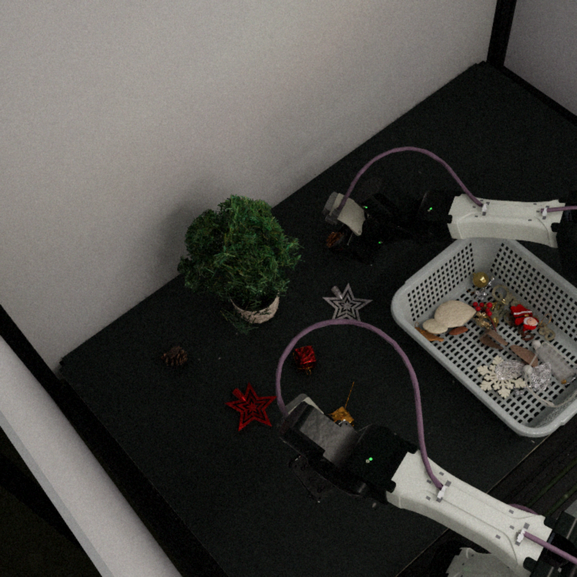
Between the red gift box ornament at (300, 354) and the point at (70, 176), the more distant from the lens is the red gift box ornament at (300, 354).
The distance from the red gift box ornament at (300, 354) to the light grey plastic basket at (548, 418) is 0.44 metres.
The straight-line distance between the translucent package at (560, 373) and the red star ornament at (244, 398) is 0.56 metres.
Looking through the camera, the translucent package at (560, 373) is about 1.45 metres away.
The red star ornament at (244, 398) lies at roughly 1.48 metres from the camera.
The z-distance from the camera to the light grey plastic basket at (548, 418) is 1.38 metres.
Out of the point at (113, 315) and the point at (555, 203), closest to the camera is the point at (555, 203).
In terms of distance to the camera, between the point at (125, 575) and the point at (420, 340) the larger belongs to the point at (420, 340).
